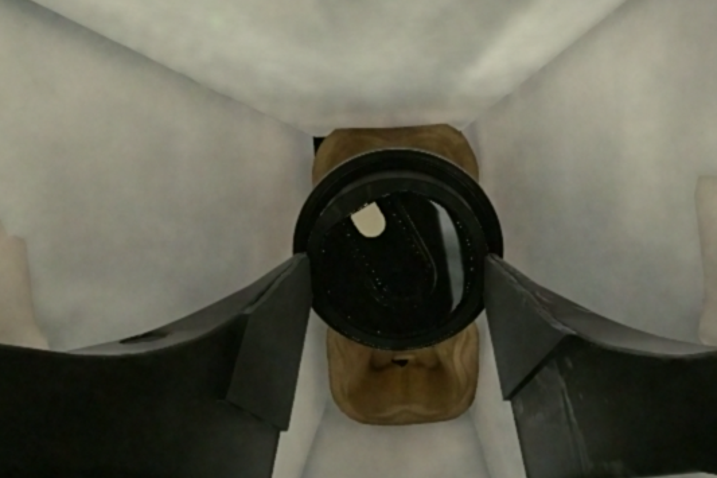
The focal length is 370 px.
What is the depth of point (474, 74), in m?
0.107
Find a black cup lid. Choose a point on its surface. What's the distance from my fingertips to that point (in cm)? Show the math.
Where the fingertips would meet: at (395, 251), depth ≈ 14.4 cm
Black cup lid: at (420, 193), depth ≈ 13.5 cm
Forward = object depth - fingertip depth = 13.5 - 14.4 = -0.9 cm
Right of the fingertips ≈ 0.9 cm
Down from the fingertips ≈ -2.1 cm
Distance = √(forward² + right² + down²) = √((-0.9)² + 0.9² + (-2.1)²) = 2.5 cm
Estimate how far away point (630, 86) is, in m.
0.077
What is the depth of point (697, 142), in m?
0.066
